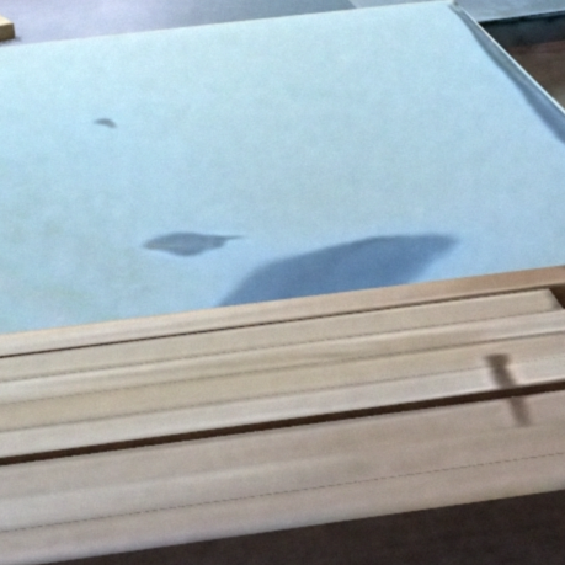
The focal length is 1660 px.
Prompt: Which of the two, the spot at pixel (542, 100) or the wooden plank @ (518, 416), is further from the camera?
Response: spot at pixel (542, 100)

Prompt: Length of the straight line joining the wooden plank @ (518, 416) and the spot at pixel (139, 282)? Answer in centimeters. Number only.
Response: 32.1

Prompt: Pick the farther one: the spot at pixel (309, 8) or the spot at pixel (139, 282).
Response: spot at pixel (309, 8)

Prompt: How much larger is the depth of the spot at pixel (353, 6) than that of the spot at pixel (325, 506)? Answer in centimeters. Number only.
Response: 160.6

